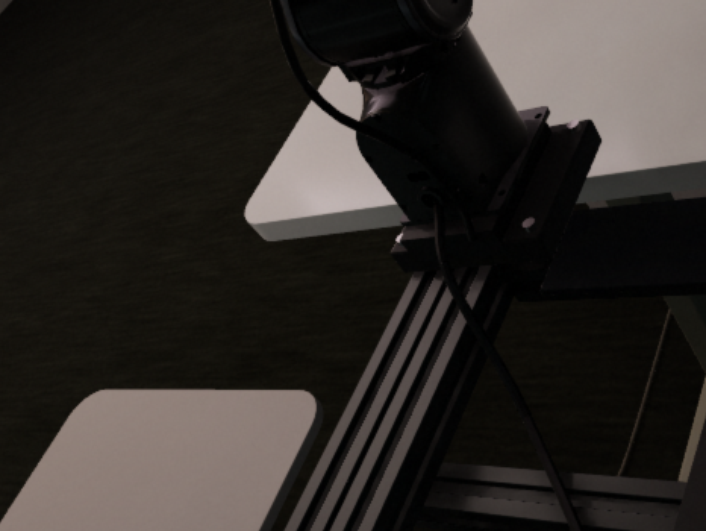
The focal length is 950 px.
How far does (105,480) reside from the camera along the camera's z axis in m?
1.292

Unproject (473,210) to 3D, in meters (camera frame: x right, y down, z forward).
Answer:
(0.073, -0.033, 0.573)

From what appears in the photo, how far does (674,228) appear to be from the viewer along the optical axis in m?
0.517

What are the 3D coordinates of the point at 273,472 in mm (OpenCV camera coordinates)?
(-90, 238, 1103)

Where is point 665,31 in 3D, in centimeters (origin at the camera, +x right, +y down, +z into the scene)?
(24.9, -18.6, 75.3)

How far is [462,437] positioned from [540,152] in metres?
1.104

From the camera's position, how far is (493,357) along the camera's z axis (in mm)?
533

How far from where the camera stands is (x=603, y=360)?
1573 millimetres

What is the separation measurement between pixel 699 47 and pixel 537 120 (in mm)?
193

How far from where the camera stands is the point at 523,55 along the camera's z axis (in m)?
0.854

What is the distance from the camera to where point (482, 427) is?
5.361 ft

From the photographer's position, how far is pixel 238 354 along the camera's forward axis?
7.341ft

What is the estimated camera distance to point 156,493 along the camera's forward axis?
3.957 feet

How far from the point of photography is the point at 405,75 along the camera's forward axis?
547 mm

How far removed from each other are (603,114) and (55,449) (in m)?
1.000
